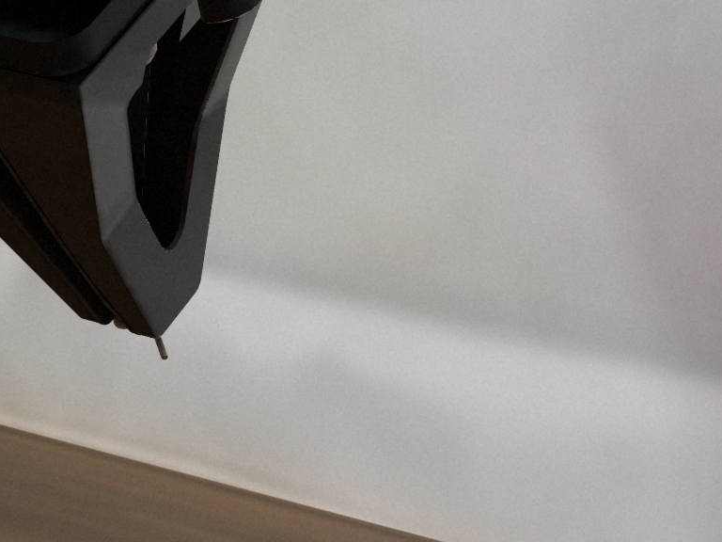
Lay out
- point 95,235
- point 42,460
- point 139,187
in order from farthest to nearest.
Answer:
point 42,460 → point 139,187 → point 95,235

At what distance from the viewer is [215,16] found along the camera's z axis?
0.391 m

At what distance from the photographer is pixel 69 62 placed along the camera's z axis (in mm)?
409

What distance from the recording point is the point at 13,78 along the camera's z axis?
1.357ft

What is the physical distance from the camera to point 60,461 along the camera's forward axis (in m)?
0.621

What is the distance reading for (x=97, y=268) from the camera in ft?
1.514

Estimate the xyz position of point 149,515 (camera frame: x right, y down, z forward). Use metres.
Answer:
(-0.039, 0.045, 0.589)

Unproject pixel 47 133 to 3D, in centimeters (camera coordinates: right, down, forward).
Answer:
(-4.2, -1.8, 42.2)

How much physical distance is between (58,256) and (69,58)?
6.5 centimetres

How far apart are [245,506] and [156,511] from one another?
1.7 centimetres

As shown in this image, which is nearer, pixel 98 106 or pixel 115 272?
pixel 98 106

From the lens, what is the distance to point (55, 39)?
1.334 feet

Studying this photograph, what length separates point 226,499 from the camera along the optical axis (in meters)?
0.597

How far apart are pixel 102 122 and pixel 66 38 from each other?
0.019 metres

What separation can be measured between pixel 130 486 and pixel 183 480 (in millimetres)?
11

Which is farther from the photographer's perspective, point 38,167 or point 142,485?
point 142,485

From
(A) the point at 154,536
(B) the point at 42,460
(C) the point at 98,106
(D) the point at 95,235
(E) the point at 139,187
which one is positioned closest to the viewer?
(C) the point at 98,106

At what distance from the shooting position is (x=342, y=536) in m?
0.576

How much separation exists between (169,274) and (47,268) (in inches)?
0.73

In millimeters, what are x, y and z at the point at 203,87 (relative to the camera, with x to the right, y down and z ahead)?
(-23, -27, 466)

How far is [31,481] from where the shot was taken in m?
0.609

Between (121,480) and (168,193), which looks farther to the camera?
(121,480)
